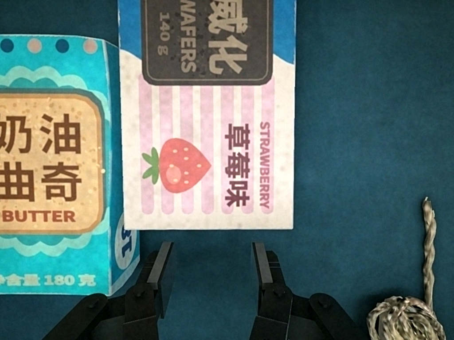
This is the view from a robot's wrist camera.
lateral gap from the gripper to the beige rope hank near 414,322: right by 13.5 centimeters
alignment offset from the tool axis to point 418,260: right by 15.0 centimeters and down by 2.8 centimeters
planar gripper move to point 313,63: right by 6.9 centimeters and up by 11.0 centimeters
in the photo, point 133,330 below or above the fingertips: below
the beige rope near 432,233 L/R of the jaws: right
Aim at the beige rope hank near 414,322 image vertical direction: down
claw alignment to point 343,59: right by 9.0 centimeters and up by 11.3 centimeters
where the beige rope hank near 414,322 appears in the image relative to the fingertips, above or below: below
